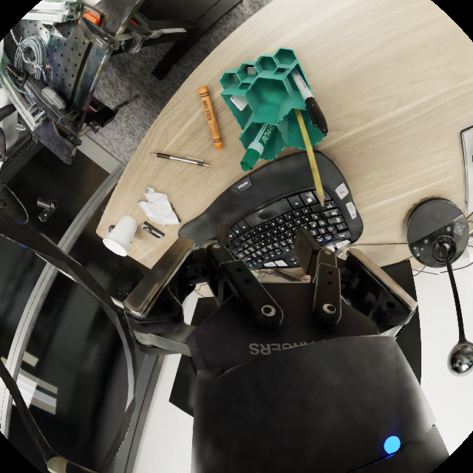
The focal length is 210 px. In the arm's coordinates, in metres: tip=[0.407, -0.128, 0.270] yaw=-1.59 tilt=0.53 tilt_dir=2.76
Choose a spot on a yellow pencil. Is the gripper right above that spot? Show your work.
Yellow pencil: pixel (307, 145)
Where the gripper would land: (280, 126)
Gap right in the picture ≈ 0.034 m
Gap up in the picture ≈ 0.022 m (measured parallel to the ground, though from here the point appears below the landing spot)
Picture right, in the arm's axes = (cos(yaw), sin(yaw)) = (cos(-1.59), sin(-1.59)) = (-0.019, -1.000)
Picture up, in the arm's axes = (-sin(yaw), cos(yaw)) = (1.000, -0.019)
Move = gap right × picture right + gap up × picture up = 0.034 × (-0.019, -1.000) + 0.022 × (1.000, -0.019) = (0.021, -0.034) m
Goal = tip + move = (0.407, -0.128) + (0.021, -0.034) = (0.428, -0.162) m
Length of the move = √(0.021² + (-0.034)²) = 0.040 m
Lined up (within 0.02 m)? 0.040 ≥ 0.02, so no
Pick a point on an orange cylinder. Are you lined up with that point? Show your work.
Orange cylinder: pixel (208, 107)
Where the gripper would land: (280, 126)
Gap right in the picture ≈ -0.115 m
Gap up in the picture ≈ 0.018 m
Picture right, in the arm's axes = (cos(yaw), sin(yaw)) = (cos(-1.59), sin(-1.59)) = (-0.019, -1.000)
Picture up, in the arm's axes = (-sin(yaw), cos(yaw)) = (1.000, -0.019)
Move = gap right × picture right + gap up × picture up = -0.115 × (-0.019, -1.000) + 0.018 × (1.000, -0.019) = (0.020, 0.115) m
Goal = tip + move = (0.407, -0.128) + (0.020, 0.115) = (0.427, -0.013) m
Length of the move = √(0.020² + 0.115²) = 0.117 m
Lined up (within 0.02 m)? 0.117 ≥ 0.02, so no
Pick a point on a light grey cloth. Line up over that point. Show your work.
Light grey cloth: pixel (159, 209)
Where the gripper would land: (280, 126)
Gap right in the picture ≈ -0.258 m
Gap up in the picture ≈ -0.267 m
Picture right, in the arm's axes = (cos(yaw), sin(yaw)) = (cos(-1.59), sin(-1.59)) = (-0.019, -1.000)
Picture up, in the arm's axes = (-sin(yaw), cos(yaw)) = (1.000, -0.019)
Move = gap right × picture right + gap up × picture up = -0.258 × (-0.019, -1.000) + (-0.267) × (1.000, -0.019) = (-0.262, 0.263) m
Goal = tip + move = (0.407, -0.128) + (-0.262, 0.263) = (0.145, 0.135) m
Length of the move = √((-0.262)² + 0.263²) = 0.371 m
Lined up before the move (within 0.02 m)? 0.371 ≥ 0.02, so no
